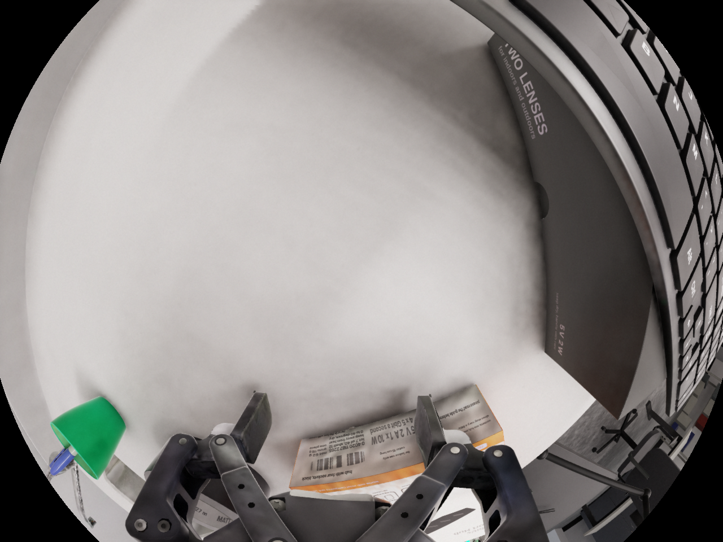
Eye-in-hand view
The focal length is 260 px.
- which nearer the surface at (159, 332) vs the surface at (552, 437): the surface at (159, 332)
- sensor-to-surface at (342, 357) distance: 14 cm
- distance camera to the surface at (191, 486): 7 cm
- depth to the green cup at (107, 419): 14 cm
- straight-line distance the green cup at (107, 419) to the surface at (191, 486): 21 cm
